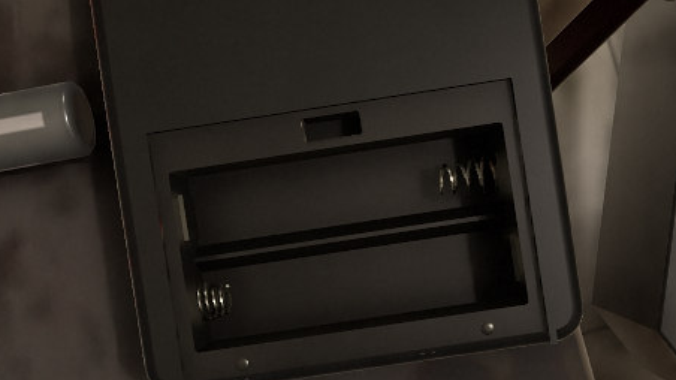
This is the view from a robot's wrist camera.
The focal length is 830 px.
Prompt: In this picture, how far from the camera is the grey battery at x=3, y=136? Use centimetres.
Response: 15.2 centimetres

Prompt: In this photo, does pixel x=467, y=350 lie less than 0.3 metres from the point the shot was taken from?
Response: yes

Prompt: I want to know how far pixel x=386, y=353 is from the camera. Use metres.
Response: 0.139 metres

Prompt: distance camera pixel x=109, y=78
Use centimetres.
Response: 14.1 centimetres

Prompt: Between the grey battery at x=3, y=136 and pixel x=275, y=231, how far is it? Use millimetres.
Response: 52 millimetres

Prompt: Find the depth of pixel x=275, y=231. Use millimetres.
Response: 156 millimetres

